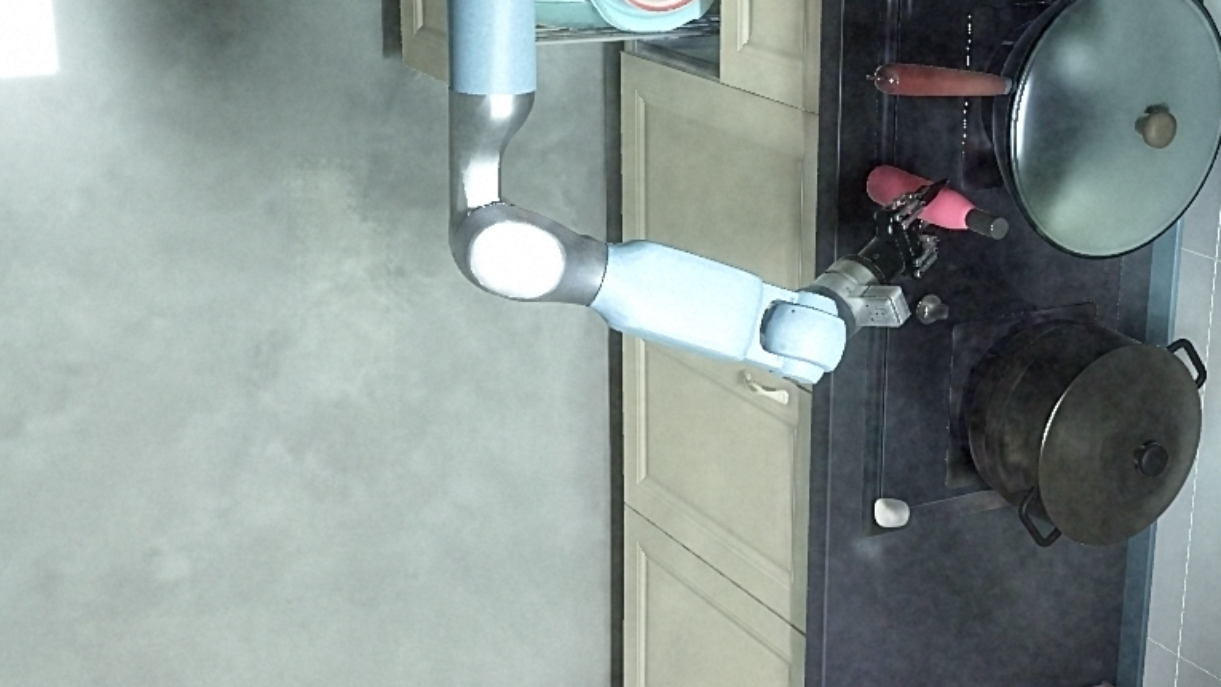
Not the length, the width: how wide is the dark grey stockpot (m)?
0.31 m
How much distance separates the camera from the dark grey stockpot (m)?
2.50 m
